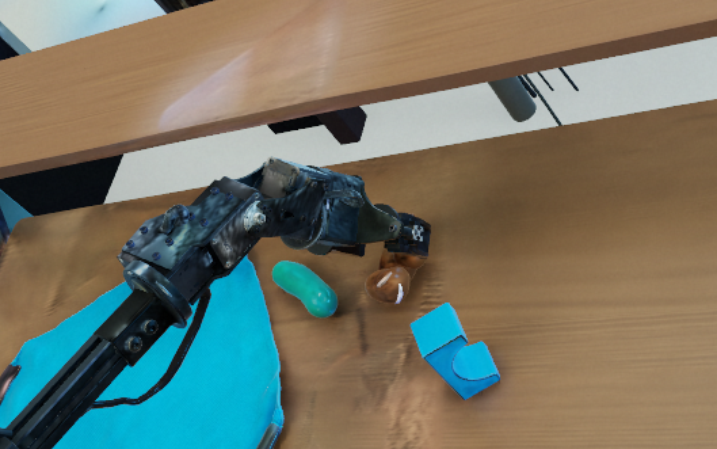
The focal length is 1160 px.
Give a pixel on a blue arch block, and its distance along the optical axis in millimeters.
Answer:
(437,335), 740 millimeters

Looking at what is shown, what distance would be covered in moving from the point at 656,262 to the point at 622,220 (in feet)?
0.150

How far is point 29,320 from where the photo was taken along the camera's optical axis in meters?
1.084

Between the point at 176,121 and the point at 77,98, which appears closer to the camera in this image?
the point at 176,121

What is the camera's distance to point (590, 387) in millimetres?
734

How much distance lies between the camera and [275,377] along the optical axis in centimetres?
85.9

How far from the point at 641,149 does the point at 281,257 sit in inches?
12.04

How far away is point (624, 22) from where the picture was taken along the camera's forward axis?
0.713 meters

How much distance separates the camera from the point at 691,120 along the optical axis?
814 millimetres

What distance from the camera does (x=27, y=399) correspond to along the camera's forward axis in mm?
1012

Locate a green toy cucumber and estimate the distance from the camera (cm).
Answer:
(305, 285), 88.3 cm

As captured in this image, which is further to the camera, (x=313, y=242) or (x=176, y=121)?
(x=176, y=121)

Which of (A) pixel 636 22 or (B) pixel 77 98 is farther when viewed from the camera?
(B) pixel 77 98

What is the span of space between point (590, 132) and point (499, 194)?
0.266ft

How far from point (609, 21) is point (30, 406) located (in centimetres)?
41.7

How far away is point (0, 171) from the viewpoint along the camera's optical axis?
1013 mm

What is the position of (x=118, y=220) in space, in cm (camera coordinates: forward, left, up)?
(110.2, 22.9, 0.4)

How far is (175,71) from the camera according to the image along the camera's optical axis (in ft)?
3.111

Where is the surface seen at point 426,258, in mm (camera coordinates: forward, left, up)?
(832, -49, -24)
